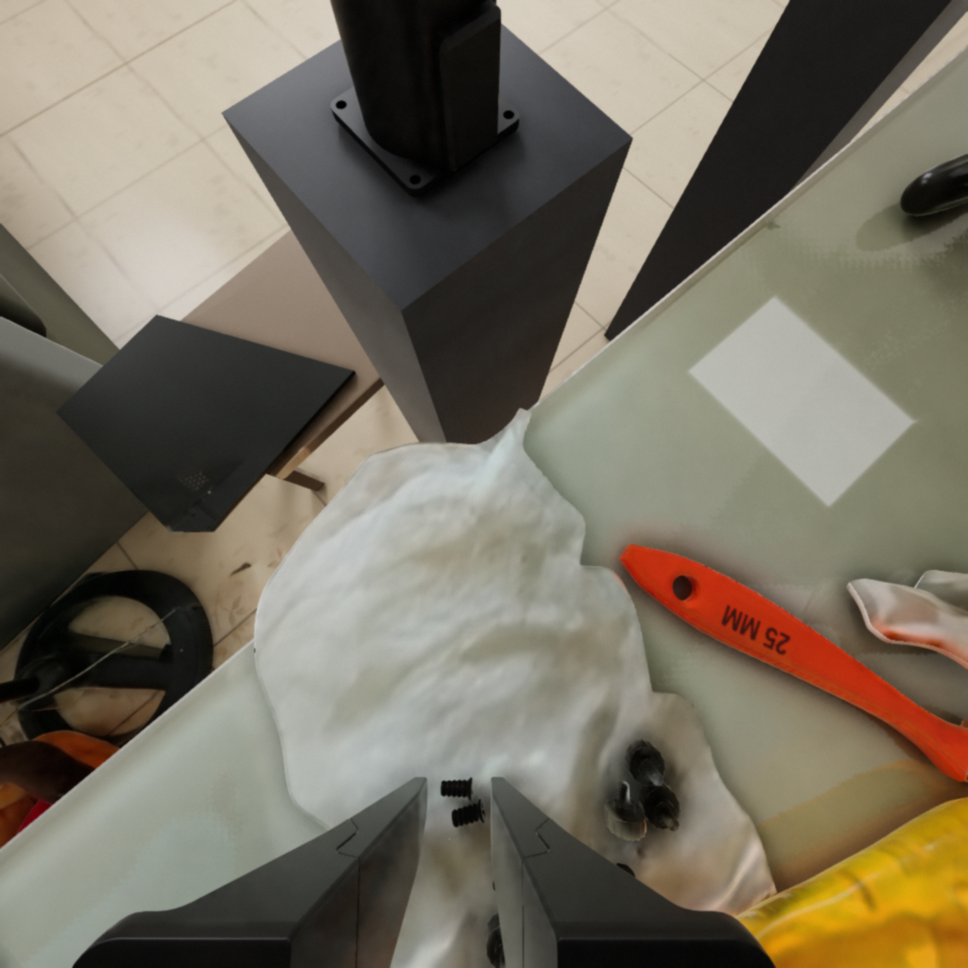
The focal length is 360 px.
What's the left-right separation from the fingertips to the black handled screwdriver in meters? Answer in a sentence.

The left/right displacement of the black handled screwdriver relative to the tool tip is 0.192 m to the right.

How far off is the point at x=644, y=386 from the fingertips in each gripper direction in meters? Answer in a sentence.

The displacement from the fingertips to the point at x=644, y=386 in the end-effector frame is 0.073 m to the right, 0.138 m up and 0.020 m forward.

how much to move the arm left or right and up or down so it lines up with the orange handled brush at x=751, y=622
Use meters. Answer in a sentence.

The end effector points straight at the orange handled brush after shifting 0.099 m to the right and 0.048 m up.

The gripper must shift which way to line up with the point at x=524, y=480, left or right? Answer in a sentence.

To line up with the point at x=524, y=480, the gripper must shift right.

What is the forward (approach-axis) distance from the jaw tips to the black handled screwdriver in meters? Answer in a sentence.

The along-axis distance from the fingertips to the black handled screwdriver works out to 0.011 m.

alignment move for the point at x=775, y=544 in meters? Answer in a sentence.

In its own frame, the gripper should go toward the point at x=775, y=544 by 0.117 m to the right and 0.074 m up.

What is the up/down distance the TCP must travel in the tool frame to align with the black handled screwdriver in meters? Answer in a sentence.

The TCP, moving up or down in the tool frame to center on the black handled screwdriver, needs to go 0.215 m up.

